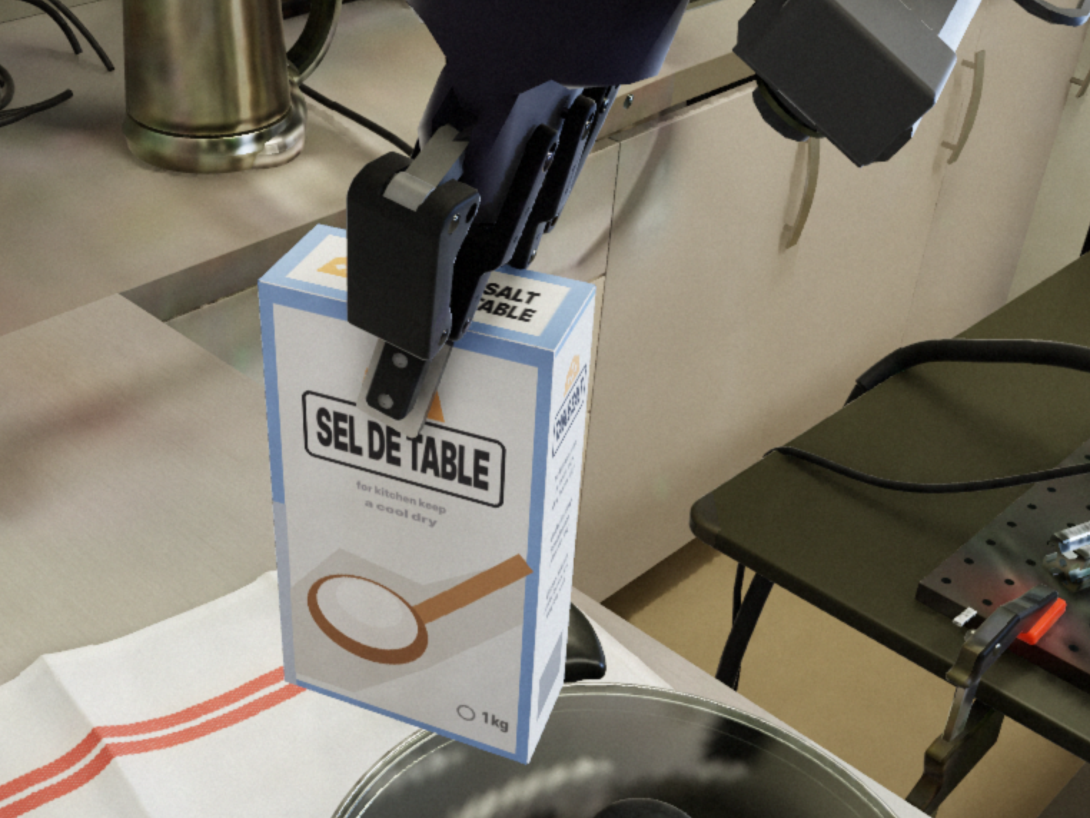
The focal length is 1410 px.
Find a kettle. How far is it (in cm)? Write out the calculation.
Position in the image: (206, 96)
Edges: (123, 36), (333, 36)
Span in the image = 333 - 123 = 210 px
Actual span ≈ 19.2 cm
Depth = focal length · actual span / span in the image = 1410 · 19.2 / 210 = 128.9 cm
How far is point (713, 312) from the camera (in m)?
1.83
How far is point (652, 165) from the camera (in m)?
1.59
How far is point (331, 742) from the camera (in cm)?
72.6
